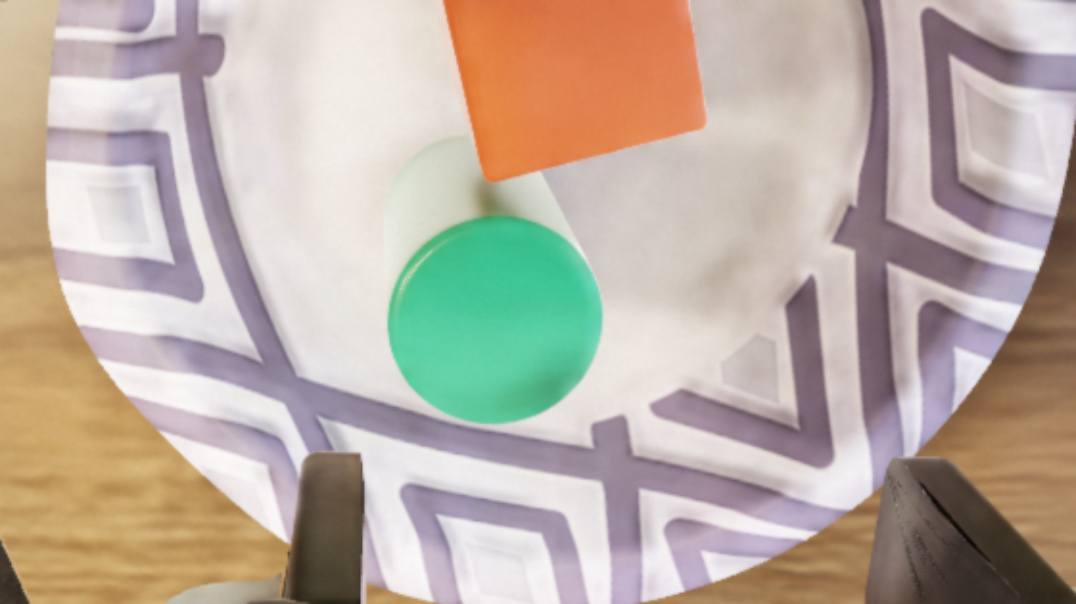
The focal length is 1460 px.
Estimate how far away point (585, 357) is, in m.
0.20
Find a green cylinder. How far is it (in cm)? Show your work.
Pixel: (507, 267)
Edge pixels: (387, 330), (573, 233)
Size in pixels = sqrt((573 - 387)^2 + (330 - 233)^2) = 210 px
True size ≈ 2.8 cm
Distance from the camera = focal length * true size / size in pixels = 1460 * 2.8 / 210 = 19.5 cm
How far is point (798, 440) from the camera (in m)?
0.24
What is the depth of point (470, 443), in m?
0.25
